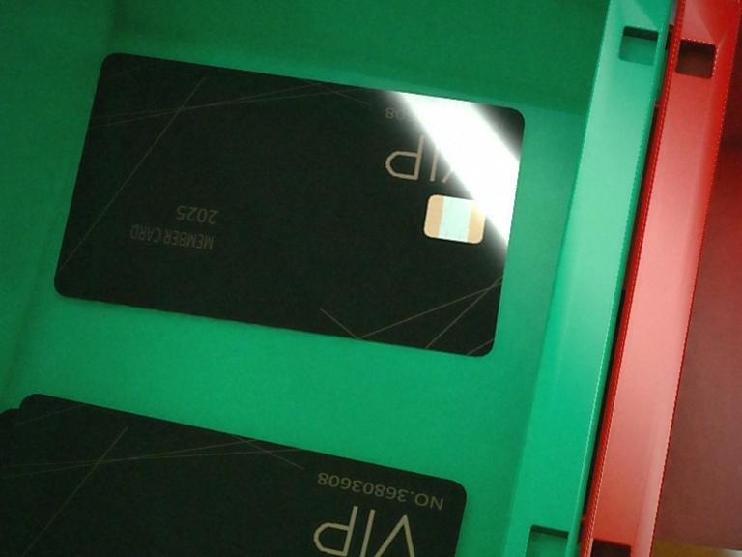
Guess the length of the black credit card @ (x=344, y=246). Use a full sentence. The span of the black credit card @ (x=344, y=246) along its longest direction is 86 millimeters.
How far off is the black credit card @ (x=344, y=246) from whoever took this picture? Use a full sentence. The black credit card @ (x=344, y=246) appears at a camera distance of 471 millimeters.
